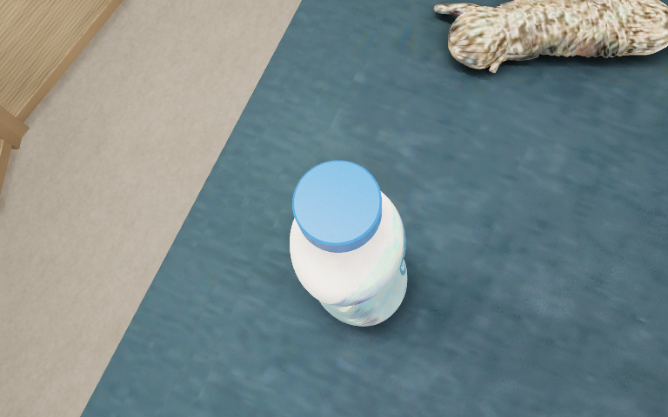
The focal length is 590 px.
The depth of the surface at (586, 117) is 45.2cm.
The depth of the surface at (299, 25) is 50.0cm.
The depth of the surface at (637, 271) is 41.3cm.
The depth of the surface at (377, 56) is 48.4cm.
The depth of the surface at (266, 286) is 43.3cm.
